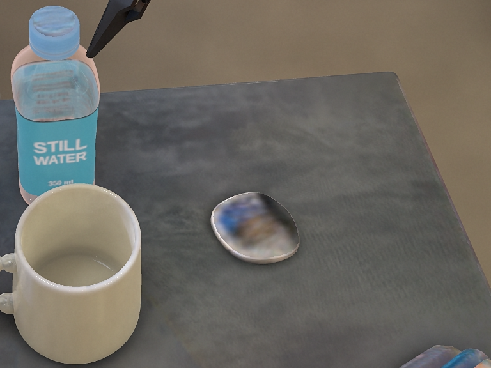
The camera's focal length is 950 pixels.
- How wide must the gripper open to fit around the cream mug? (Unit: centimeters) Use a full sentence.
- Side to side, the width of the cream mug is about 11.2 centimeters.
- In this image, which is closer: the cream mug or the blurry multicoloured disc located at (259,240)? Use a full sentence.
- When the cream mug and the blurry multicoloured disc located at (259,240) are compared by distance to the camera, the closer is the cream mug.
